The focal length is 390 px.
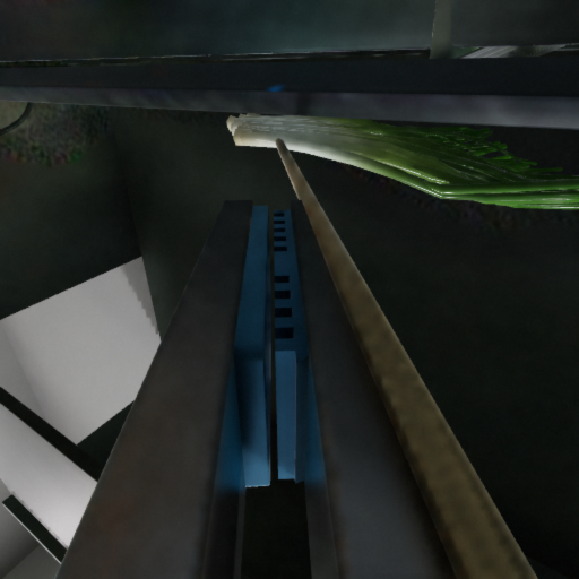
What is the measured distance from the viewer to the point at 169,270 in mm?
1038

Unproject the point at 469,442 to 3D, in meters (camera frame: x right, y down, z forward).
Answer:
(0.347, 0.295, 0.752)

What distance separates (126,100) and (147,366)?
4.684ft

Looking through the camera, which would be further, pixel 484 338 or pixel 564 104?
pixel 484 338

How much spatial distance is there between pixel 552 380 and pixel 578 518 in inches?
11.58

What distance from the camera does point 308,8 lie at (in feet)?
0.364

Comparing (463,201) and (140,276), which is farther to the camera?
(140,276)

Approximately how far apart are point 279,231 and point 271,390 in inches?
39.07

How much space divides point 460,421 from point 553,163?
1.569 ft

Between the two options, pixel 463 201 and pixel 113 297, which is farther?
pixel 113 297

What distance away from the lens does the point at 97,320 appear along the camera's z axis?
1491 millimetres

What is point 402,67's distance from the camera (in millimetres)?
96

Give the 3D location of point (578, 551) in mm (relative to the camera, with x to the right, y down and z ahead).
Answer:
(536, 486, 725)

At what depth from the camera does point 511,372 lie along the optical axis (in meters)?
0.645

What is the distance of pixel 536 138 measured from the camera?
1.620ft

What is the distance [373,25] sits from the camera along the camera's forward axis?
10.5 centimetres

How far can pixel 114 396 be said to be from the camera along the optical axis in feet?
5.668
